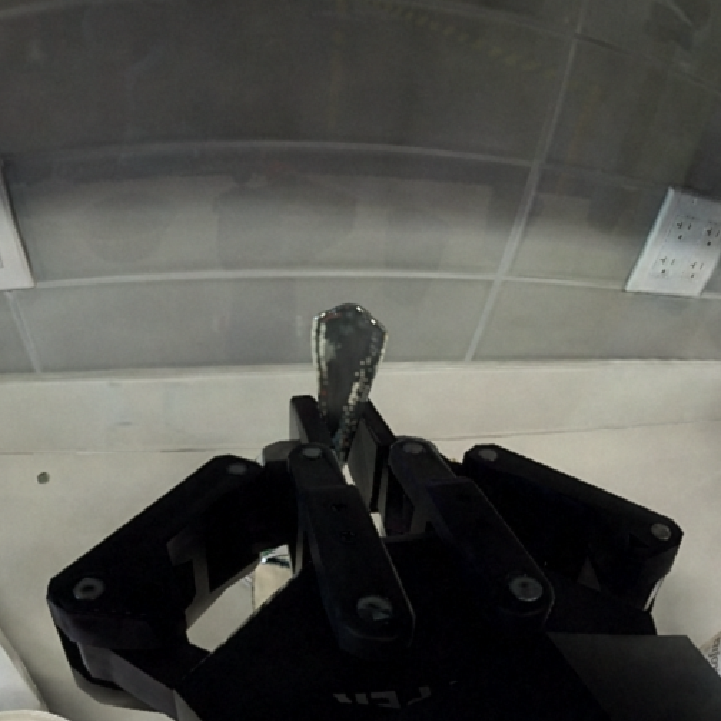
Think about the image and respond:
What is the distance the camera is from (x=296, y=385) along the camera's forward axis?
483 mm

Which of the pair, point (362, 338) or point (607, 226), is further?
point (607, 226)

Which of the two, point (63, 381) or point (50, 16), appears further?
point (63, 381)

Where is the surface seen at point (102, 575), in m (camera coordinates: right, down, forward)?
(-0.042, 0.036, 0.076)

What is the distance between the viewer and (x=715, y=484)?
60.5 centimetres

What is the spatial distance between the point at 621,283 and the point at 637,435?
10.07 inches

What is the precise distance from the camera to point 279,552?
376mm

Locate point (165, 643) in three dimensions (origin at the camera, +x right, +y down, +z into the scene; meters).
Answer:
(-0.029, 0.045, 0.071)

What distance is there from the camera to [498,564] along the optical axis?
84mm

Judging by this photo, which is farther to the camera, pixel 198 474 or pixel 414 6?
pixel 414 6

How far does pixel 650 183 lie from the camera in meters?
0.400

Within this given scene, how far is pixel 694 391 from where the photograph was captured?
0.634 meters

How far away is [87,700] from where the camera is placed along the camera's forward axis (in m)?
0.322

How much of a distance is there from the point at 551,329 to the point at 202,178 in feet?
1.155

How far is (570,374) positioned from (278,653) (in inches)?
21.13

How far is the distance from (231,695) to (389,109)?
1.110ft

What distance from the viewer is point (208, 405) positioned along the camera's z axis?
1.574ft
